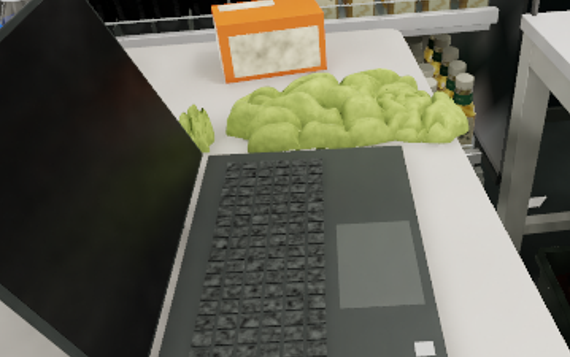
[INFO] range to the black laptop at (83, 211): 49.6 centimeters.
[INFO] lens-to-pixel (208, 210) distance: 65.1 centimeters.
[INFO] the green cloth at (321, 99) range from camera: 79.2 centimeters.
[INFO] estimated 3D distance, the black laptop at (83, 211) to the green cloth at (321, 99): 38.2 centimeters.
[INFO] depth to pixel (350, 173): 68.3 centimeters.
